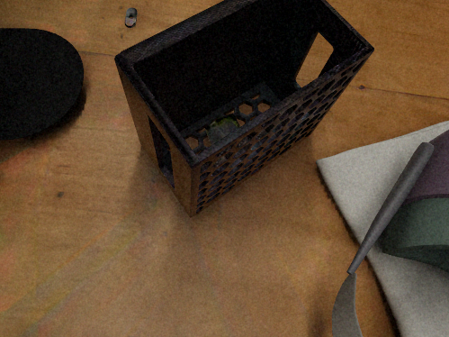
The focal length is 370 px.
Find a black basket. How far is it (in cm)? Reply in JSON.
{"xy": [189, 64], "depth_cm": 24.4}
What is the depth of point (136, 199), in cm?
30.8
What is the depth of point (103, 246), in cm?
29.1
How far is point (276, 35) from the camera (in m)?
0.29
